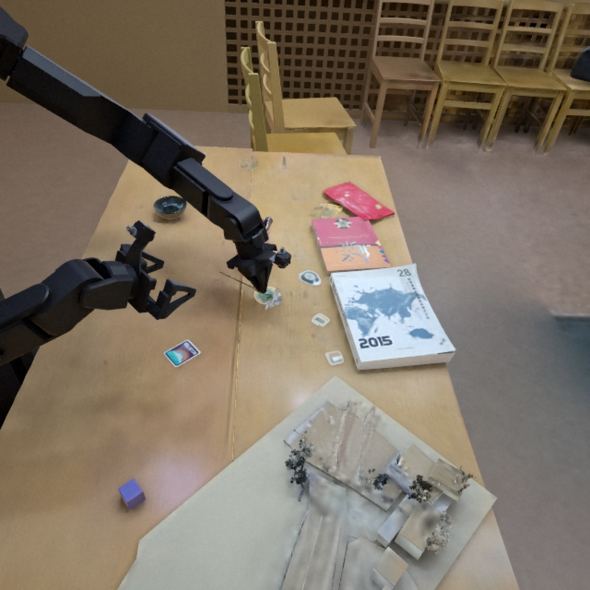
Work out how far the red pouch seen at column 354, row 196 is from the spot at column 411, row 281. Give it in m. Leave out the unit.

0.433

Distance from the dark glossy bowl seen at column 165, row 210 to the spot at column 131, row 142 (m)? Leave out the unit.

0.299

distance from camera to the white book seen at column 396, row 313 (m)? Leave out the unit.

1.074

